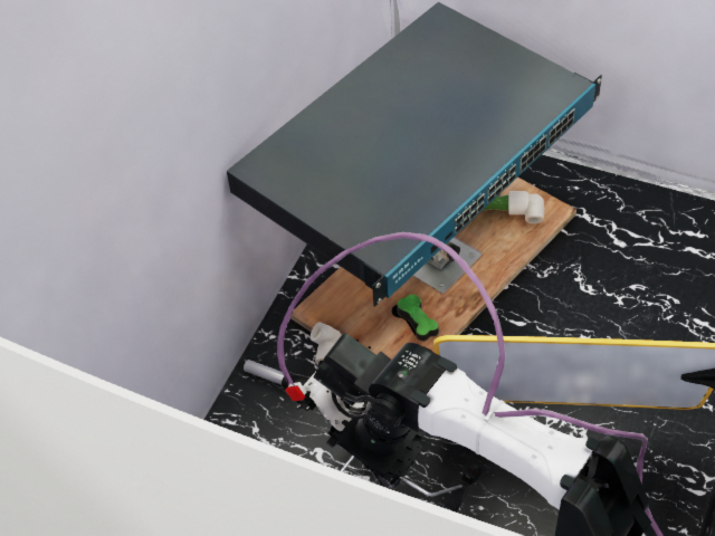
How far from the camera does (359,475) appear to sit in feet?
5.739

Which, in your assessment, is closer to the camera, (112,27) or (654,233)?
(112,27)

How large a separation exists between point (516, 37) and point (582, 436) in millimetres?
649

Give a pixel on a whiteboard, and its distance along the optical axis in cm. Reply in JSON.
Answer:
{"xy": [550, 362], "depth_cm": 154.7}

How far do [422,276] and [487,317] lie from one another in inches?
4.72

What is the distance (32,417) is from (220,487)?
0.137 meters

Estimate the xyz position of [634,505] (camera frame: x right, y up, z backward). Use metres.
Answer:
(0.288, -0.247, -1.318)

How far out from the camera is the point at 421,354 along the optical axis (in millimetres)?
1365

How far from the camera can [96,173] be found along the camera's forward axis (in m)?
1.381

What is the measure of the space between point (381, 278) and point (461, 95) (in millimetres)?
338

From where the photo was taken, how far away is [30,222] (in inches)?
50.65

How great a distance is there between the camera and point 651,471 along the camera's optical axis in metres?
1.728

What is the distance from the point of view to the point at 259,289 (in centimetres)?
190.2

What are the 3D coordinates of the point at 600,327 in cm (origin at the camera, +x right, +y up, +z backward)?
(36.2, -8.9, -188.8)

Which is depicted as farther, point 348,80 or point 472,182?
point 348,80

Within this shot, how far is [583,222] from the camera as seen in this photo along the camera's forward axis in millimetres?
2022

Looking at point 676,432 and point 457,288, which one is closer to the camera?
point 676,432

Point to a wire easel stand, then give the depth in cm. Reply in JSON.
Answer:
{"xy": [460, 490], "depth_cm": 163.9}

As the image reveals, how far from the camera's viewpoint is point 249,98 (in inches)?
67.07
